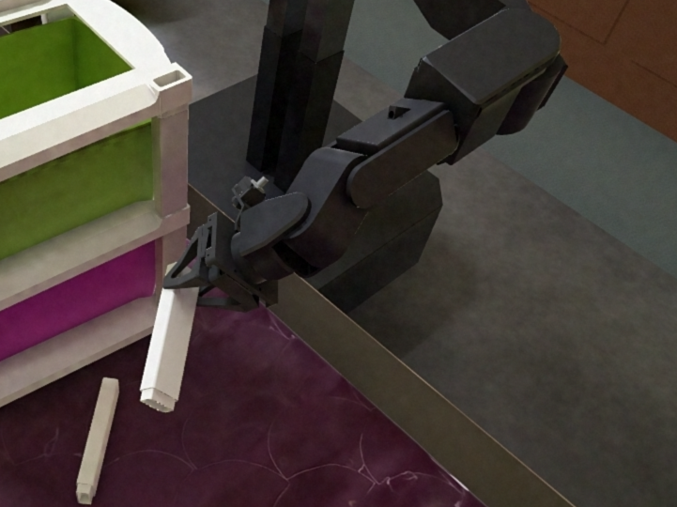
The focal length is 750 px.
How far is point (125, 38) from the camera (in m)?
0.856
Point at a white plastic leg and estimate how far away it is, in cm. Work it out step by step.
Position in the image: (178, 334)
Edge pixels: (150, 344), (186, 351)
Apparent span = sqrt((186 - 150)^2 + (351 - 344)^2) = 37 px
Real span ≈ 4.0 cm
Distance = focal length * real span / apparent span = 750 * 4.0 / 37 = 81.1 cm
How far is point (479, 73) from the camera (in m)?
0.755
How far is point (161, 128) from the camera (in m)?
0.818
